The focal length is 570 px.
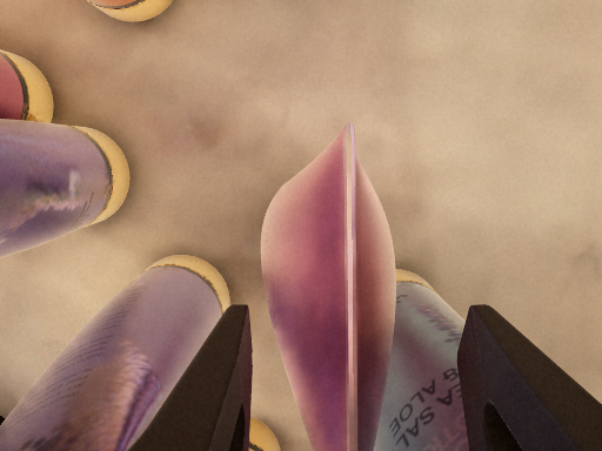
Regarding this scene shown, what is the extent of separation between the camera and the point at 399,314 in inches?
8.53

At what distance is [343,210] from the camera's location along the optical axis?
8.6 centimetres

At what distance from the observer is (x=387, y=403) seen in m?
0.176

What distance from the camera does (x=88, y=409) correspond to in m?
0.122

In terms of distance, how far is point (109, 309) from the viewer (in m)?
0.197

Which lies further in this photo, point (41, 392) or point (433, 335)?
point (433, 335)

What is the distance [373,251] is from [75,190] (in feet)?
0.491

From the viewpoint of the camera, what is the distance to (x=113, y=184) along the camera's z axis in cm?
25.2

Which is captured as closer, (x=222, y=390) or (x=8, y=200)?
(x=222, y=390)

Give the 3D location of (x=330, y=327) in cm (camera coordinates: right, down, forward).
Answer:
(0.5, 1.7, 9.2)

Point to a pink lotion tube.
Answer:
(340, 340)

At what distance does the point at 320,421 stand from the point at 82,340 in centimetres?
10.2

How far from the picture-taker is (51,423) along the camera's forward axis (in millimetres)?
122

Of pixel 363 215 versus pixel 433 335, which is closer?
pixel 363 215

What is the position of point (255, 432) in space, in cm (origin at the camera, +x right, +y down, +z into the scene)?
(-2.2, 10.2, 27.9)

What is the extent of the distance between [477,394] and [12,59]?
0.242m

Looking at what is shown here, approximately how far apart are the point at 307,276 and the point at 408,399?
0.085m

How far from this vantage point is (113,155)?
25.9 cm
